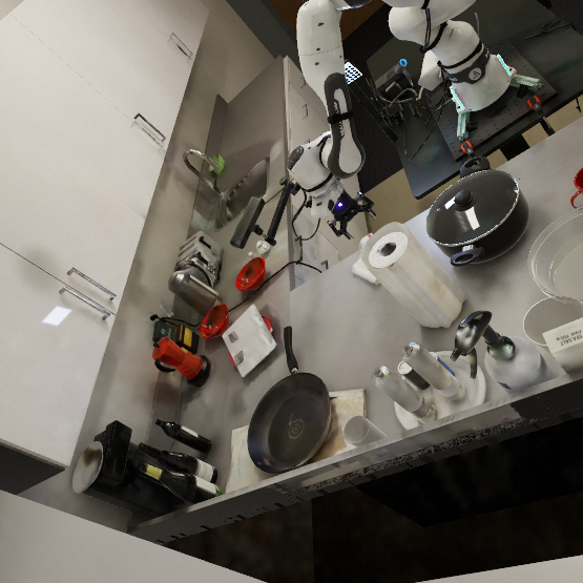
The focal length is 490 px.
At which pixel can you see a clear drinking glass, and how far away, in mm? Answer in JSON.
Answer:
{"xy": [355, 433], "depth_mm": 1211}

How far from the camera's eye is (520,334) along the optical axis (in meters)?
1.171

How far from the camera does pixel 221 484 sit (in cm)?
153.1

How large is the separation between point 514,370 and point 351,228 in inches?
80.57

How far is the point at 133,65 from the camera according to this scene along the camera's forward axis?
2.478 m

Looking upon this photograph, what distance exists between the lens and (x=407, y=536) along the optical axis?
201.1 cm

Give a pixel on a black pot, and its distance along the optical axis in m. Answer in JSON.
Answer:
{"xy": [521, 219], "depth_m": 1.282}

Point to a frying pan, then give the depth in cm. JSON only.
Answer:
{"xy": [280, 441], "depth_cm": 145.8}

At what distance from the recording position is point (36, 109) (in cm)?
174.8

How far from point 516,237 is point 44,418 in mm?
1296

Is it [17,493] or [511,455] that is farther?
[511,455]

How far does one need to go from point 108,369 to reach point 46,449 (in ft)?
2.078

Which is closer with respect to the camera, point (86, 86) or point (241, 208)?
point (86, 86)

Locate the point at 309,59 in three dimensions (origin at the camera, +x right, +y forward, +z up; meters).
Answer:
(0.041, 1.247, 0.574)

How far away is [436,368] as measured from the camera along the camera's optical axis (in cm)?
108.8

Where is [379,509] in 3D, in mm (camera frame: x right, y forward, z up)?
(385, 2152, -962)

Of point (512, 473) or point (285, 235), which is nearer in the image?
point (512, 473)

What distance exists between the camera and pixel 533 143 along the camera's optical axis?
281.6 cm

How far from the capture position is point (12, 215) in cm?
143.9

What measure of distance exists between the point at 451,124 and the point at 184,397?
1.409 m

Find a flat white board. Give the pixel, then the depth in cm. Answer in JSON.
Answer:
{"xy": [243, 335], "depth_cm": 186.9}
